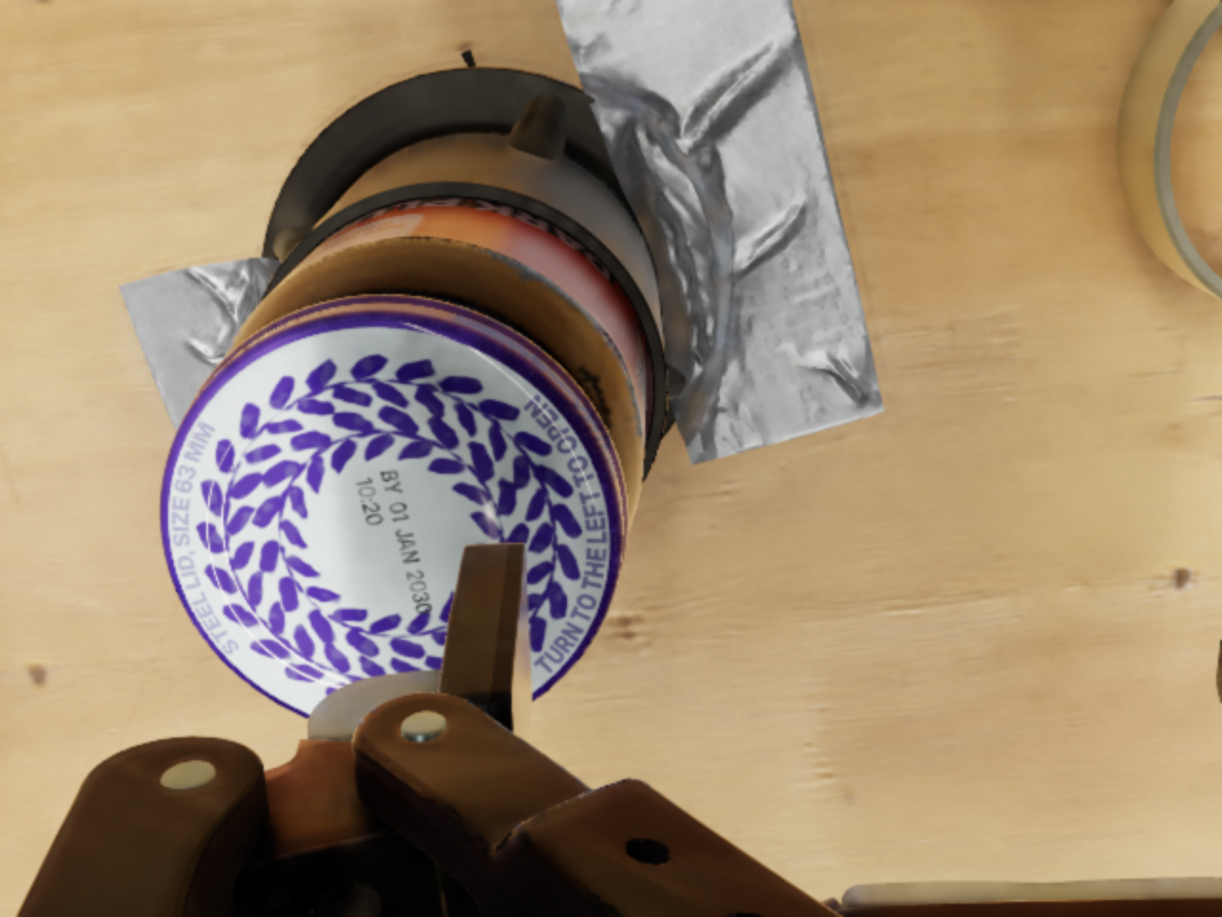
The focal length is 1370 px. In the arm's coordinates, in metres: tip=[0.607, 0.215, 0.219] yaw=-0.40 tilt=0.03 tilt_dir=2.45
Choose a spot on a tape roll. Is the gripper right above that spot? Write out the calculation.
Tape roll: at (1144, 203)
Going straight down, the gripper lands at: (757, 283)
Gap right in the image ≈ 0.081 m
Gap up in the image ≈ 0.020 m
Image right, in the arm's axes = (cos(yaw), sin(yaw)) = (cos(-0.40), sin(-0.40)) = (0.921, -0.389)
Image up, in the arm's axes = (-sin(yaw), cos(yaw)) = (0.389, 0.921)
Move = gap right * image right + gap up * image up = 0.081 * (0.921, -0.389) + 0.020 * (0.389, 0.921) = (0.082, -0.013) m
Target = tip + move = (0.607, 0.215) + (0.082, -0.013) = (0.689, 0.202) m
Length of the move = sqrt(0.082^2 + (-0.013)^2) = 0.083 m
Lined up (within 0.02 m)? 0.083 >= 0.02, so no
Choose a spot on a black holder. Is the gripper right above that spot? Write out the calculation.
Black holder: at (556, 165)
Going straight down, the gripper lands at: (757, 283)
Gap right in the image ≈ -0.045 m
Gap up in the image ≈ 0.031 m
Image right, in the arm's axes = (cos(yaw), sin(yaw)) = (cos(-0.40), sin(-0.40)) = (0.921, -0.389)
Image up, in the arm's axes = (-sin(yaw), cos(yaw)) = (0.389, 0.921)
Move = gap right * image right + gap up * image up = -0.045 * (0.921, -0.389) + 0.031 * (0.389, 0.921) = (-0.029, 0.046) m
Target = tip + move = (0.607, 0.215) + (-0.029, 0.046) = (0.578, 0.261) m
Length of the move = sqrt((-0.029)^2 + 0.046^2) = 0.054 m
Lined up (within 0.02 m)? 0.054 >= 0.02, so no
